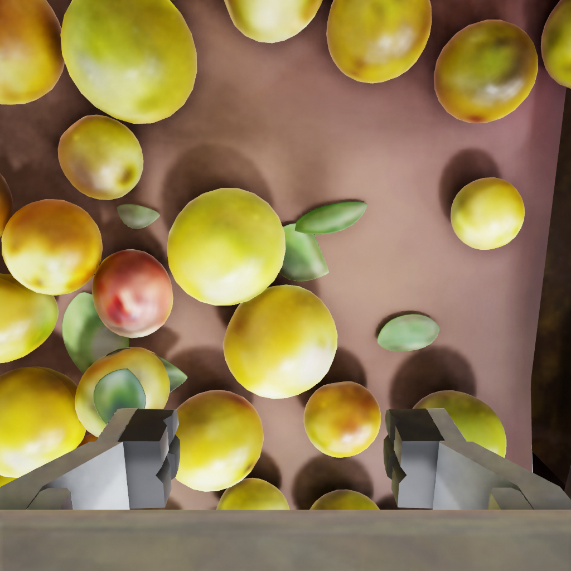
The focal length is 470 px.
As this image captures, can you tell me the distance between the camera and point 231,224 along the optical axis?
0.16 metres

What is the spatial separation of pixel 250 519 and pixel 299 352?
94 millimetres

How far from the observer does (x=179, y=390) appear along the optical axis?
0.685 ft

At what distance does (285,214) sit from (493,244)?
3.22 inches

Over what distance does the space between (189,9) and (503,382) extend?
208 mm

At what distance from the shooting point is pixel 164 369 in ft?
0.61

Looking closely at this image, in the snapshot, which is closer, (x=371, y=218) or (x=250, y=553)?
(x=250, y=553)

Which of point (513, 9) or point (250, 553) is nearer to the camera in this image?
point (250, 553)

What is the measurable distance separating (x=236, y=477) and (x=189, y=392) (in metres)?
0.05

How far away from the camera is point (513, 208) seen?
6.82 inches

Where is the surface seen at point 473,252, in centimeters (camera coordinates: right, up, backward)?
(8.2, 1.4, -20.4)

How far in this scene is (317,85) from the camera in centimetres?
18.1

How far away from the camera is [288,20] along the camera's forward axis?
0.15 m

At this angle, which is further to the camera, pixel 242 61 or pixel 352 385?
pixel 352 385

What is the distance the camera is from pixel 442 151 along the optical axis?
0.628 ft

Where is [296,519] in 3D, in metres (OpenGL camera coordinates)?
(0.002, -0.035, -0.070)

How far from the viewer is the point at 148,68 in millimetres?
140
